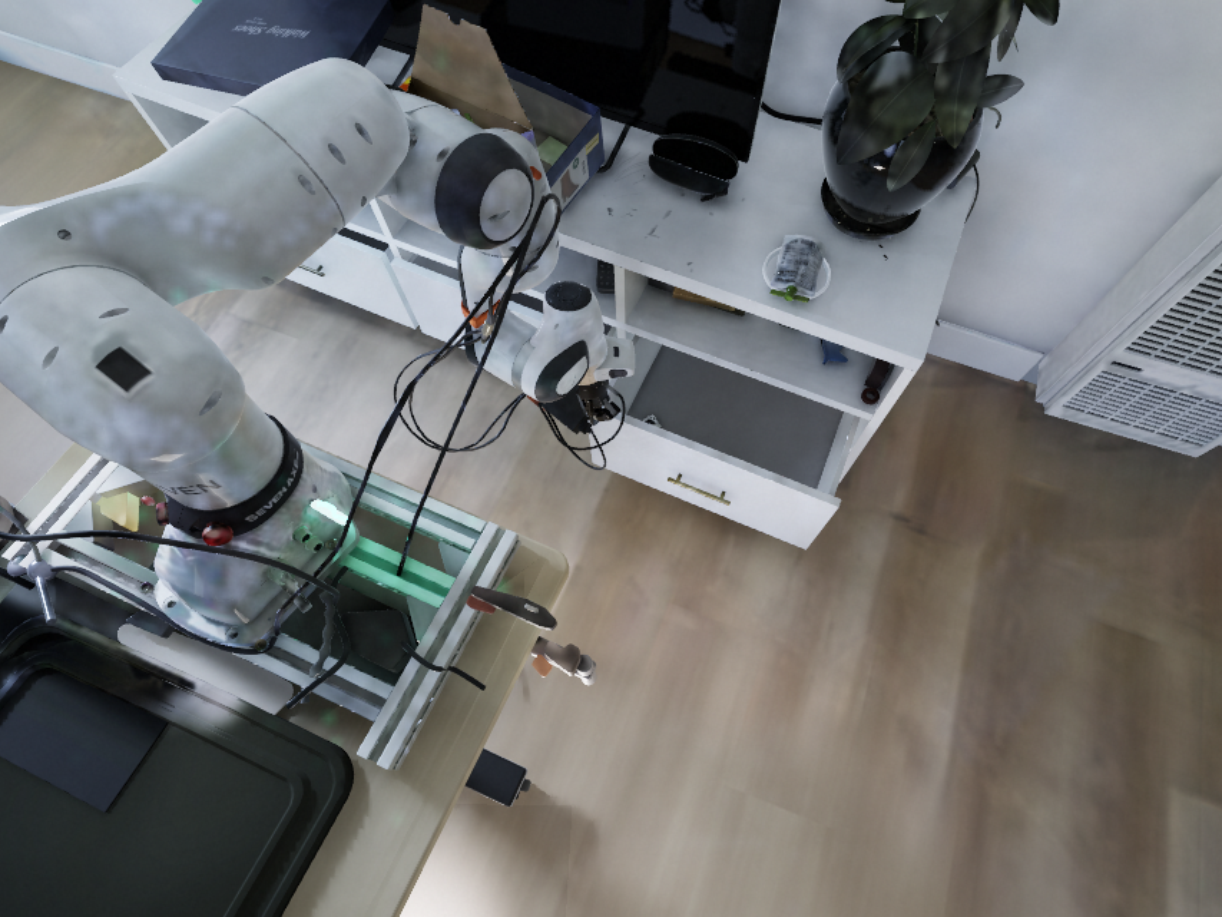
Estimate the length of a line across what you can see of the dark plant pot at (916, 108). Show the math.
Physical size ≈ 24.6 cm
Opposite edges: (845, 42), (982, 125)
Apparent size = √((982 - 845)² + (125 - 42)²) = 160 px
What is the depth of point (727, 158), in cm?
122.4
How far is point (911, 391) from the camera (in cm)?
176.5
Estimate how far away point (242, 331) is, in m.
1.772
